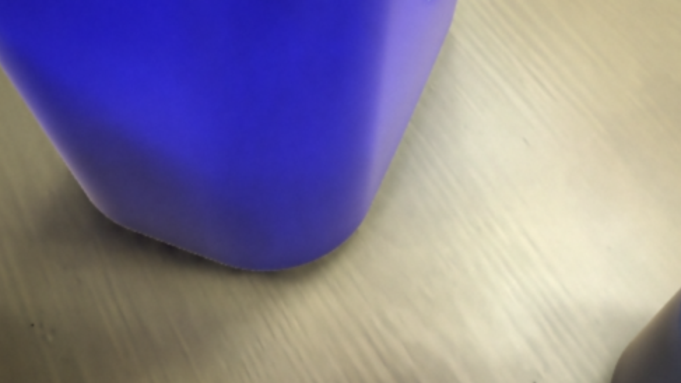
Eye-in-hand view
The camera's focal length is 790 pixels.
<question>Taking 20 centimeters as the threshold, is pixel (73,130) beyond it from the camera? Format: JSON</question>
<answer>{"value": true}</answer>
